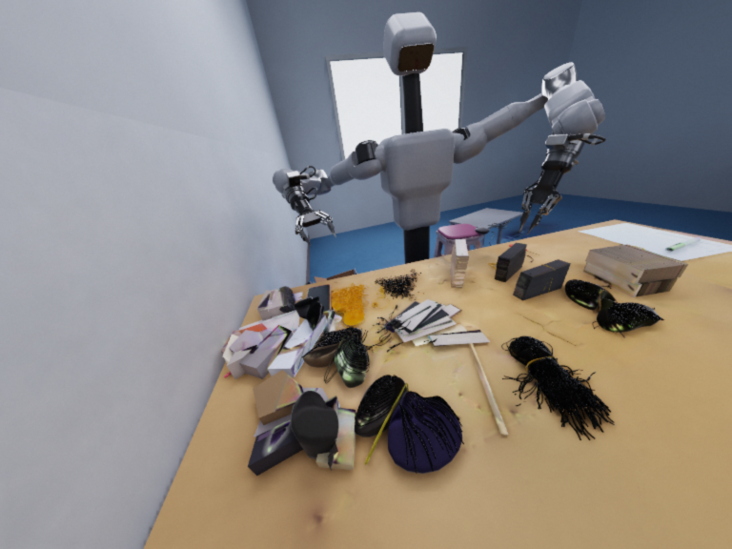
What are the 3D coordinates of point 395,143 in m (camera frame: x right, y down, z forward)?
(0.110, -0.495, 0.826)

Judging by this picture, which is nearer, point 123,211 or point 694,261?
point 123,211

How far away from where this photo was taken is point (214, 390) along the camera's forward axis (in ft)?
1.492

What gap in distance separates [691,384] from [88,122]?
1.017 m

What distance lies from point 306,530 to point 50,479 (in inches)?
10.34

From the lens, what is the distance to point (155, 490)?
0.307 metres

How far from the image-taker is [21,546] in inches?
7.35

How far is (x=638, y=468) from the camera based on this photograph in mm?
274

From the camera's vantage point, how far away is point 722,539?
0.725ft

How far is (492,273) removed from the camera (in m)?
0.708

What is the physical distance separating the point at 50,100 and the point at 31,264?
0.227m

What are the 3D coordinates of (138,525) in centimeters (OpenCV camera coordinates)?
(-28.7, 31.7, 27.7)

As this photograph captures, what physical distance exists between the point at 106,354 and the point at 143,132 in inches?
16.89

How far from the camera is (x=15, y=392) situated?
0.202 m

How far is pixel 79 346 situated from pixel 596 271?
1041mm

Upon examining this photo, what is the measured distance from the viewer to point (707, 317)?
454mm

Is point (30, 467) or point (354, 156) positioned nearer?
point (30, 467)

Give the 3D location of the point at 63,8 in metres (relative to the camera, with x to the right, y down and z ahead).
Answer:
(-0.454, -0.400, 0.329)

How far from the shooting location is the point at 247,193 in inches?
39.13

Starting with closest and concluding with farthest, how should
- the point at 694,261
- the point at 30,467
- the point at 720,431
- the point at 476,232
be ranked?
1. the point at 30,467
2. the point at 720,431
3. the point at 694,261
4. the point at 476,232

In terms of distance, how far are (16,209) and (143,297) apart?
16.4 cm

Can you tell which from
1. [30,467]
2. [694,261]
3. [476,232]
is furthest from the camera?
[476,232]

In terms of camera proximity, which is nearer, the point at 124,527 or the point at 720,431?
the point at 124,527
